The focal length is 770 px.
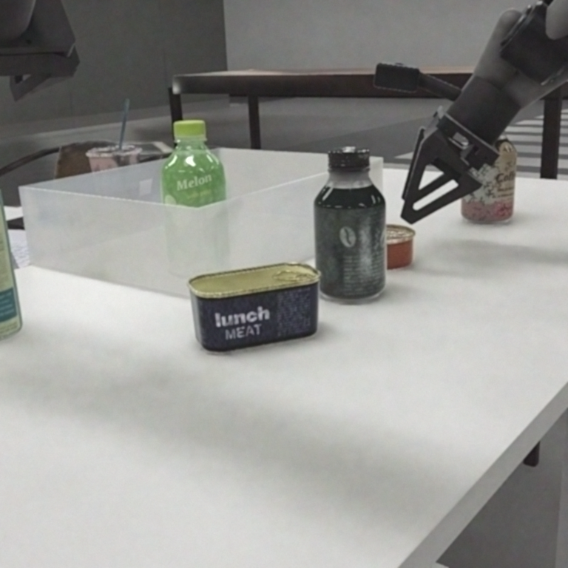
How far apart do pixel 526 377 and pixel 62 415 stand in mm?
310

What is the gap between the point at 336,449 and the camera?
0.444 metres

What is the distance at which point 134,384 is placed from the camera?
1.778 ft

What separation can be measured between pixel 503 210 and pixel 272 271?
0.423 meters

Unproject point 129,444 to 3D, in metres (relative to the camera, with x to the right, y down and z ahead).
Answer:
(-0.092, 0.096, 0.459)

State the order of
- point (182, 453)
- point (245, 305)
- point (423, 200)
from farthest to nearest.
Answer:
point (423, 200), point (245, 305), point (182, 453)

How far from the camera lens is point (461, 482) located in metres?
0.406

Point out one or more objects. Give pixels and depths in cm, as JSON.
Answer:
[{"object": "black bottle", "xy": [359, 239], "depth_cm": 66.8}, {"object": "gold lidded rectangular can", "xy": [235, 295], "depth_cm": 57.3}]

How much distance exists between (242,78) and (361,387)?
1733 mm

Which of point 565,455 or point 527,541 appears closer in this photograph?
point 565,455

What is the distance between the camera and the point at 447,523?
1.251 feet

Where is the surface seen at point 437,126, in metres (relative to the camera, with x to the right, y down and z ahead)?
(0.142, -0.145, 0.713)

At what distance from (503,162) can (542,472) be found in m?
1.170

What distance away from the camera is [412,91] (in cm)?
73.5

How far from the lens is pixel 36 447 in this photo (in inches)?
18.12

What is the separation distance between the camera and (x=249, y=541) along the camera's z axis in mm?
365

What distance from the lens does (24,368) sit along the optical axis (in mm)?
577

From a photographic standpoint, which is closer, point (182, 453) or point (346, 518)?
point (346, 518)
